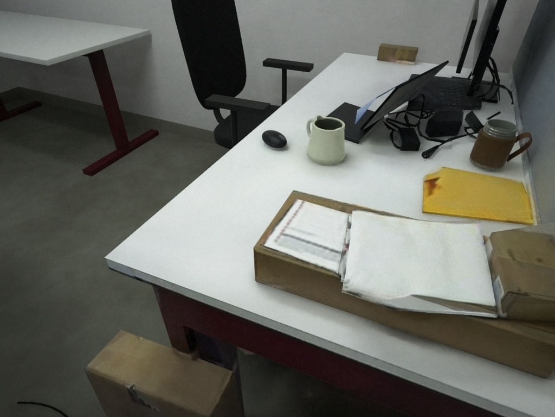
The breadth of the brown container is about 4.2 inches.
Given the white paper at (322, 225) and the carton at (385, 52), the farther one from the lens is the carton.
From the lens, the white mailer is about 19.8 inches away.
From where the picture was taken, the brown container is about 34.2 inches away.
A grasp on the black power supply at (445, 126) requires a jaw opening of about 3.9 inches.
